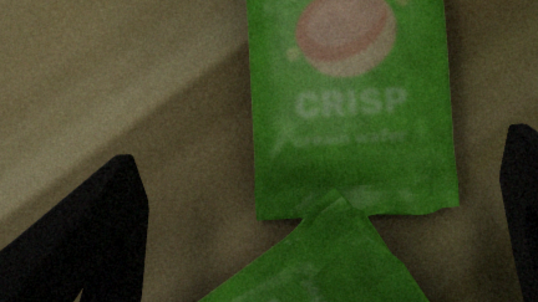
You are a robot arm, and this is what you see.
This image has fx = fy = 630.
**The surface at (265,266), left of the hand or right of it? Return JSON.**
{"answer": "left"}

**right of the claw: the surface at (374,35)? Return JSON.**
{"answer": true}

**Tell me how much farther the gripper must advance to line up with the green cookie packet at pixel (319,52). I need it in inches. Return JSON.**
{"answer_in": 1.7}

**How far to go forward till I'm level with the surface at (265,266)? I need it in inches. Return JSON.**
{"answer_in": 0.3}

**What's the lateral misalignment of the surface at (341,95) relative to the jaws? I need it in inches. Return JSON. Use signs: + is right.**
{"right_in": 0.2}

